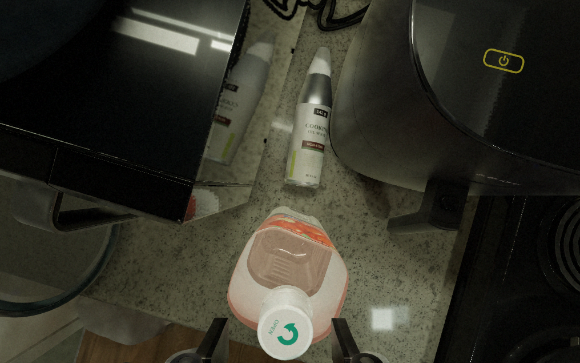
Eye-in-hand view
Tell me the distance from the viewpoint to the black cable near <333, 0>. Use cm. I'd say 42.5 centimetres.
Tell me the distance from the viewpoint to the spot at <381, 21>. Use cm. I'd say 22.9 centimetres.
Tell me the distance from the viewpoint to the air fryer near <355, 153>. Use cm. I'd say 35.7 centimetres.
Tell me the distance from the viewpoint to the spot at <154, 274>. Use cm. I'd say 45.1 centimetres.
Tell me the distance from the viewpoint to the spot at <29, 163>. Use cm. I'd say 17.4 centimetres.
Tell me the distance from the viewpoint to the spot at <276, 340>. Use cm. I'd say 14.7 centimetres.
